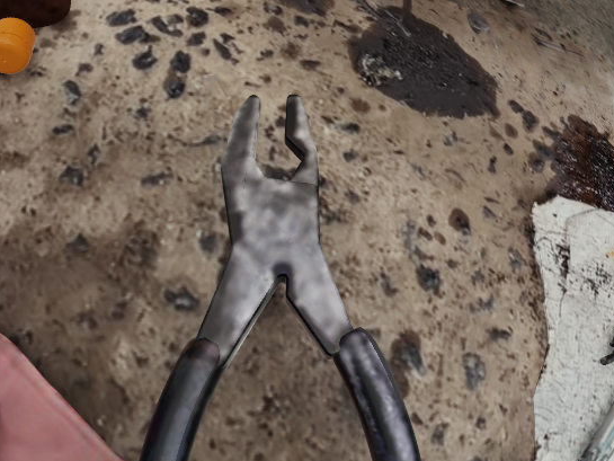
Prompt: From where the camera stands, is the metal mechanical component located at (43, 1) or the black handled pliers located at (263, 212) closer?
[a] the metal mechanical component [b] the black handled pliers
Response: [b]

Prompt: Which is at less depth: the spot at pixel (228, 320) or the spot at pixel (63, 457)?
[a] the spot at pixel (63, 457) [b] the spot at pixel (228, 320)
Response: [b]

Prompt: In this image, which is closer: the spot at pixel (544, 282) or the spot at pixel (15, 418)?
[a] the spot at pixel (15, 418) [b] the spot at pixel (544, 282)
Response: [a]

